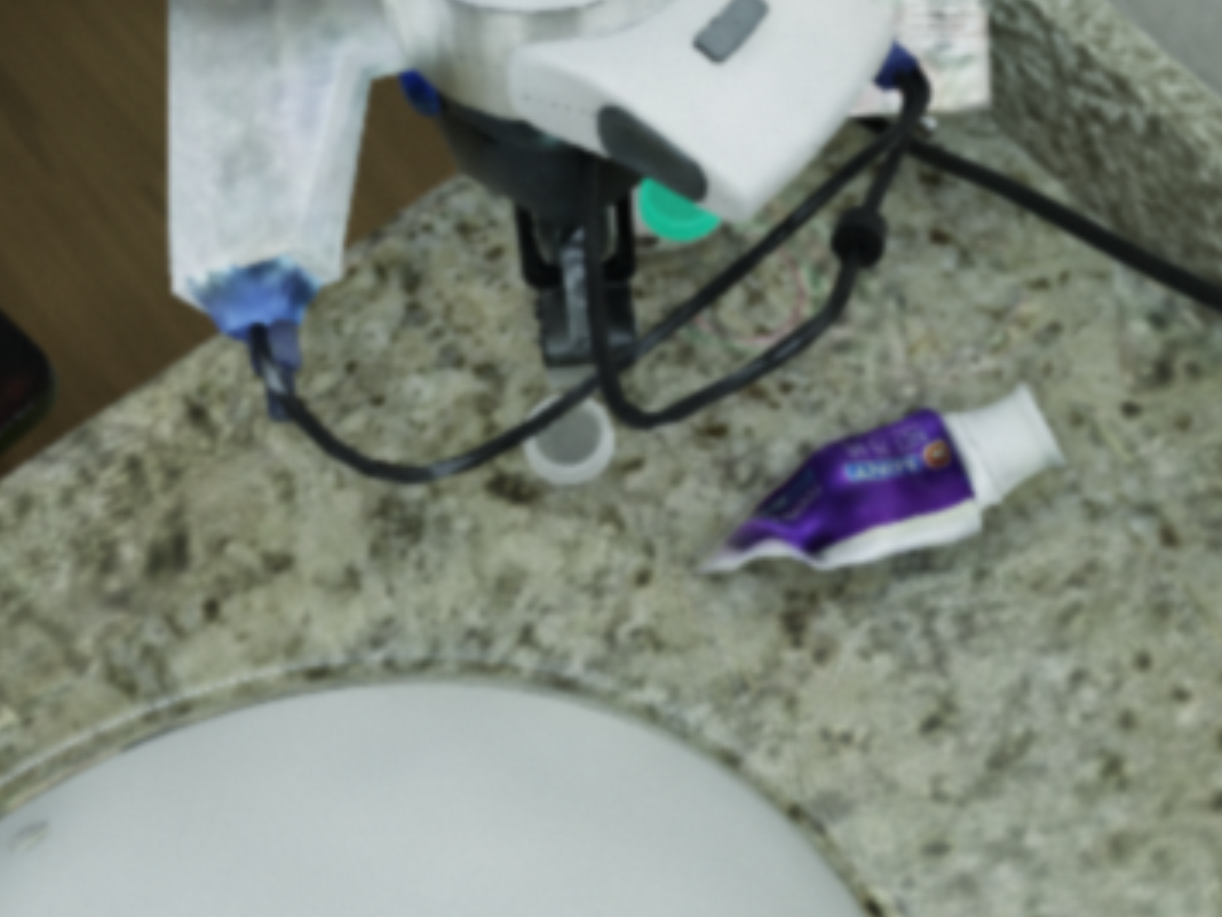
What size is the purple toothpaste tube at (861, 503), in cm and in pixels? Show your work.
Actual size: about 9.5 cm
Opposite edges: (707, 561), (981, 459)
Size in pixels = sqrt((981 - 707)^2 + (561 - 459)^2) = 292 px
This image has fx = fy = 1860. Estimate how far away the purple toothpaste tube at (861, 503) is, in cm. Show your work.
Depth = focal length * actual size / size in pixels = 1860 * 9.5 / 292 = 60.5 cm
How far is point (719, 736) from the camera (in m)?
0.590
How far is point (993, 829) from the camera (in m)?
0.573
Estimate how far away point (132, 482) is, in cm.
63.8
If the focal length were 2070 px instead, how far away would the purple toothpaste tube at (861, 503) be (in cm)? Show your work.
Depth = focal length * actual size / size in pixels = 2070 * 9.5 / 292 = 67.3 cm
